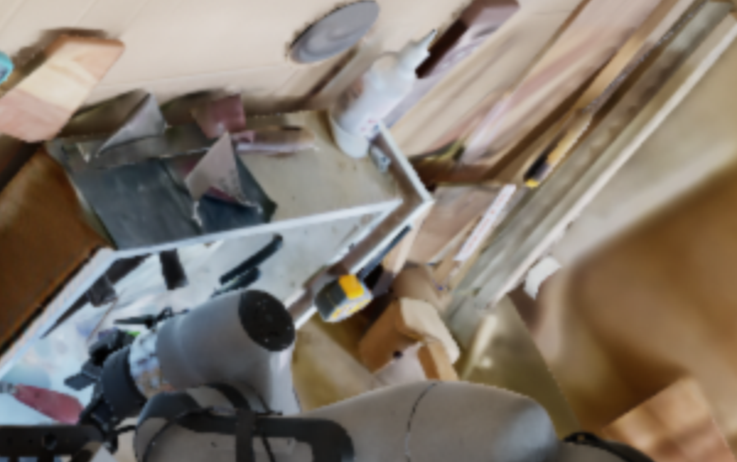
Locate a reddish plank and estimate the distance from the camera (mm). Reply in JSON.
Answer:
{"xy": [583, 45], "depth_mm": 2405}

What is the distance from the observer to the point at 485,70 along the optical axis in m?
2.30

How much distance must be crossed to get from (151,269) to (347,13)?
1.458 ft

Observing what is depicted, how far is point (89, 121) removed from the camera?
1.77m

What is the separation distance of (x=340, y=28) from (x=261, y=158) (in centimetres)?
15.8

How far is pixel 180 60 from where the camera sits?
5.779 ft

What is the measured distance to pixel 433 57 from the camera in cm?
209.1

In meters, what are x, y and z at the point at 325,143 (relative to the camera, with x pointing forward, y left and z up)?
(1.986, 0.047, 0.095)

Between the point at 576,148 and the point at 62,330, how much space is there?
31.80 inches

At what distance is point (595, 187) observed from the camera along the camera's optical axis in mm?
2609

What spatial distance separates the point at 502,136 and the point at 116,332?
74.3cm

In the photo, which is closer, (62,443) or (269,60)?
(62,443)

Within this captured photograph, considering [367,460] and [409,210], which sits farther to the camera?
[409,210]

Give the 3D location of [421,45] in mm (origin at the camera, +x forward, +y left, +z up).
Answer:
(1961, -57, 200)

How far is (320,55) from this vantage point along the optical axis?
192.7cm

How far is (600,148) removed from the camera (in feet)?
8.54

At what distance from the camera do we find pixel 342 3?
186.0cm

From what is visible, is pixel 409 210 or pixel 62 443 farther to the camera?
pixel 409 210
